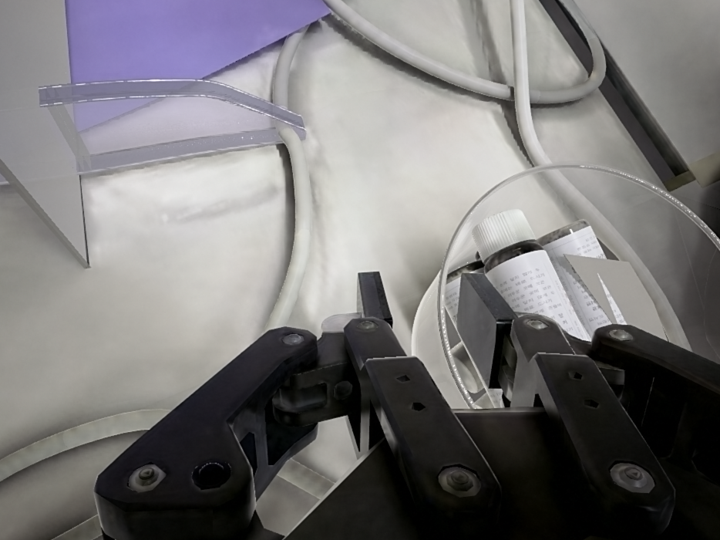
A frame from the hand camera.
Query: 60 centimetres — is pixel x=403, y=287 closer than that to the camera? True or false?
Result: True
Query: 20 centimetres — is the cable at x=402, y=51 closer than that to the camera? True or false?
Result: False
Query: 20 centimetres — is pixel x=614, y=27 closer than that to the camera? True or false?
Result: False
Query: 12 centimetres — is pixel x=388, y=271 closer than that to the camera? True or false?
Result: False
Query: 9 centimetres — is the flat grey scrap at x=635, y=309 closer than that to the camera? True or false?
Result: False
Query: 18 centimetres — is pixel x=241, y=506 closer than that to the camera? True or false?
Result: True
